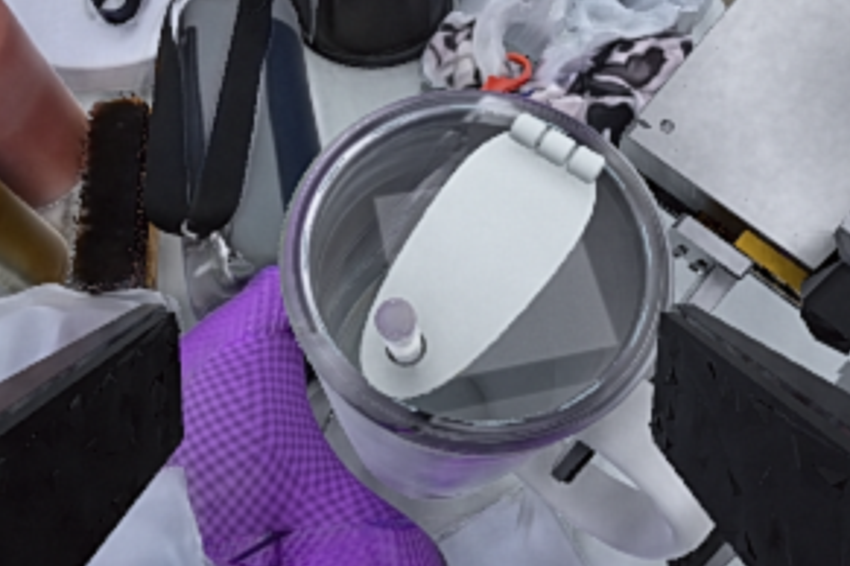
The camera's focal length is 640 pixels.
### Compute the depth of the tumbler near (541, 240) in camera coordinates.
17 cm

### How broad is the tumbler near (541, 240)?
10 cm

